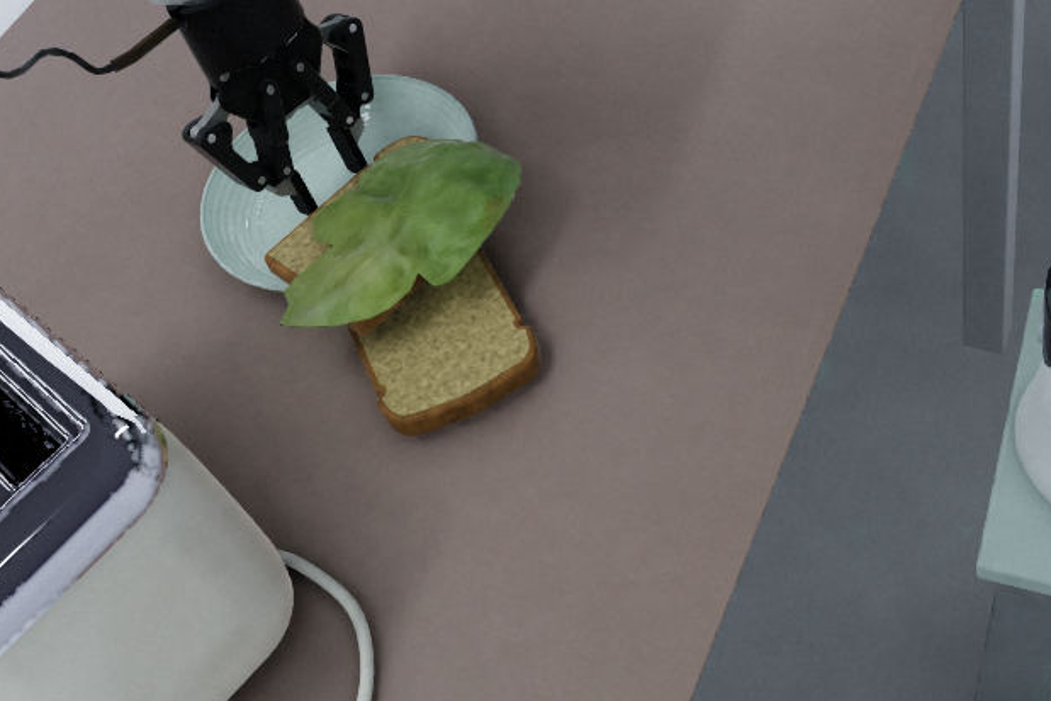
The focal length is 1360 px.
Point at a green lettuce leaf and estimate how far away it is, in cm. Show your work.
Pixel: (404, 231)
Opposite edges: (294, 327), (494, 147)
Size in the image = √((494 - 294)² + (327 - 147)²) = 269 px
True size ≈ 17.2 cm
Depth = focal length × true size / size in the image = 1360 × 17.2 / 269 = 87.0 cm
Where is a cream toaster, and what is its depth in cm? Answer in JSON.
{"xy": [43, 560], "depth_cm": 58.9}
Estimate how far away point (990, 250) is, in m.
1.45
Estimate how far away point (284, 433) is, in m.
0.83
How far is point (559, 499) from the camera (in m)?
0.74
